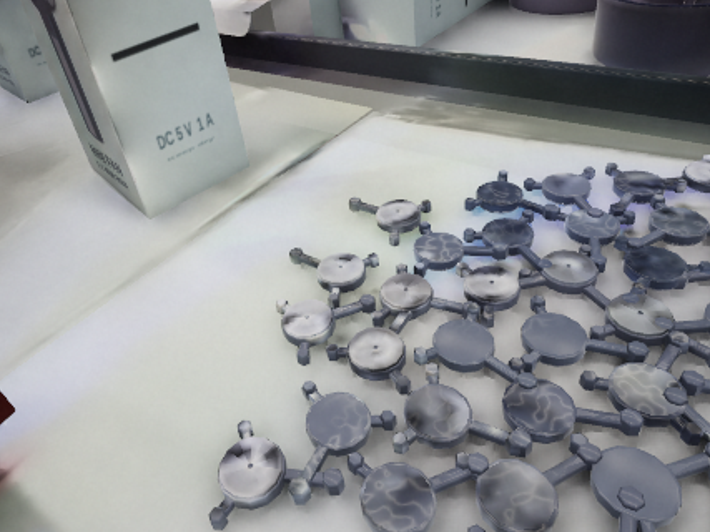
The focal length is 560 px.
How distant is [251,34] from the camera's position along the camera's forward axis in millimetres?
402

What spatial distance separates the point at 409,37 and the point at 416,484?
0.352m

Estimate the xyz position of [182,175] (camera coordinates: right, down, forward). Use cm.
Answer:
(-8.3, -4.3, 26.0)

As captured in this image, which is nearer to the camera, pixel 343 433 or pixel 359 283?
pixel 343 433

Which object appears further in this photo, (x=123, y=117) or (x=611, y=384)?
(x=123, y=117)

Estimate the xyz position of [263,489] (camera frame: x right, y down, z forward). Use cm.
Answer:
(-2.4, 5.7, 14.8)

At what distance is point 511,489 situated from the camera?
14.5cm

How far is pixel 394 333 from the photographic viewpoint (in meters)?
0.184

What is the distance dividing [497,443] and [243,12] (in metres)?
0.331

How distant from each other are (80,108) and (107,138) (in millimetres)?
26

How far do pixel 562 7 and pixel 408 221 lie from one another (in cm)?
30.9

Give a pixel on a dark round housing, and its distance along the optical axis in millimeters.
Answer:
(707,37), 318 millimeters

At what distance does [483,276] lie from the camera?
7.87 inches

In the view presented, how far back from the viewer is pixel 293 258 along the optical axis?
0.221 m

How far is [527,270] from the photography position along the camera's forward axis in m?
0.203

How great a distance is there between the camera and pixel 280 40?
15.31 inches

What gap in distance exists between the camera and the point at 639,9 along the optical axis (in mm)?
322

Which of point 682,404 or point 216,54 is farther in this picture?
point 216,54
